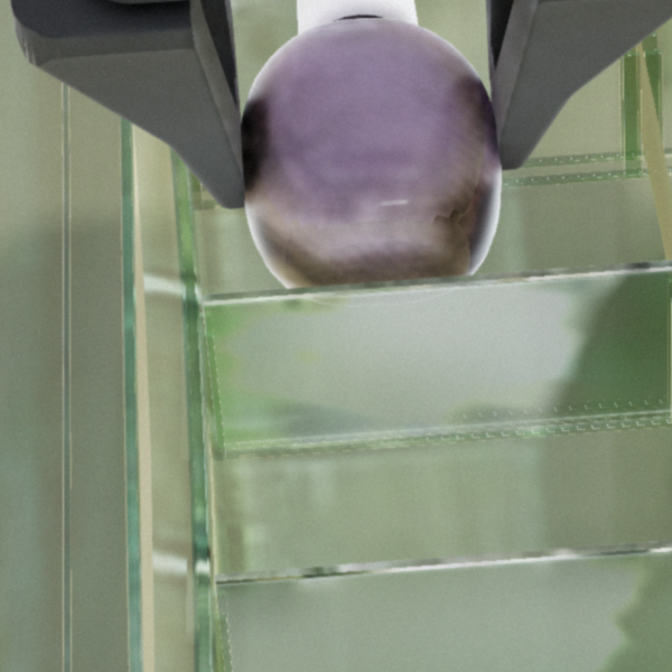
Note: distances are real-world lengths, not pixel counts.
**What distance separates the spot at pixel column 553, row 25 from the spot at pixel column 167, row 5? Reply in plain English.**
About 0.046 m apart.

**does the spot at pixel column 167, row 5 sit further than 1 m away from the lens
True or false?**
False.

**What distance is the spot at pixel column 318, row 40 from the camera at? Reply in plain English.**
It's 0.585 m away.

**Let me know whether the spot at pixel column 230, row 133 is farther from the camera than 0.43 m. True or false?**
True.

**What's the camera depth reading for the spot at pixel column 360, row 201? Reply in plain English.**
It's about 0.561 m away.

